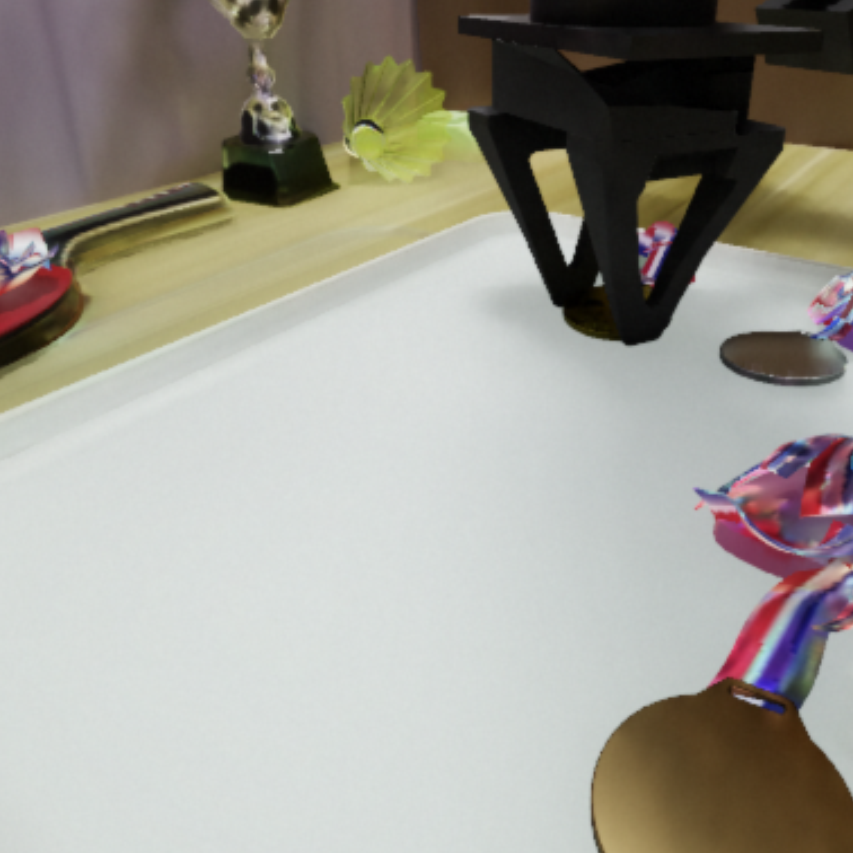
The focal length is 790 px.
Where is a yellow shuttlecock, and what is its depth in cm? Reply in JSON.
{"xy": [398, 143], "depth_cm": 53.7}
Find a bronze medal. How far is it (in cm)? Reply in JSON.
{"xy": [770, 811], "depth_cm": 11.7}
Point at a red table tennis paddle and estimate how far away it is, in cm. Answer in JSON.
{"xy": [44, 317], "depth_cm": 27.6}
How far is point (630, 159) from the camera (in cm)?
21.3
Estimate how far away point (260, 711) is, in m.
0.138
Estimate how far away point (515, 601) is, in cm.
16.2
